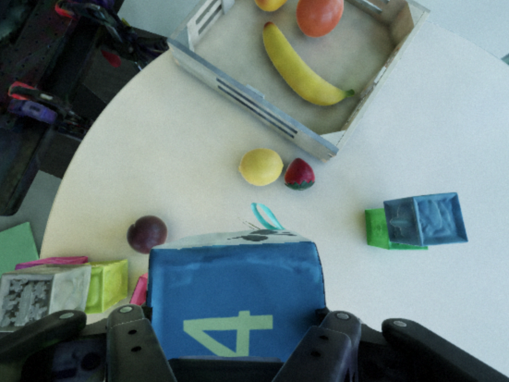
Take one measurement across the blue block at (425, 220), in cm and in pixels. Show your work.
Real span ≈ 5.5 cm
Edge pixels: (422, 195), (428, 245)
Span in pixels = √((428 - 422)² + (245 - 195)²) = 50 px
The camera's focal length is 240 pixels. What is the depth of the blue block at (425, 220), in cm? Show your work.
Depth = focal length × real span / span in pixels = 240 × 5.5 / 50 = 26.4 cm
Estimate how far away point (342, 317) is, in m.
0.089
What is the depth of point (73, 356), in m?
0.080
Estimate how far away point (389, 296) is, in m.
0.352
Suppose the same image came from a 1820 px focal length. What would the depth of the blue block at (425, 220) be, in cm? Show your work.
Depth = focal length × real span / span in pixels = 1820 × 5.5 / 50 = 200.2 cm
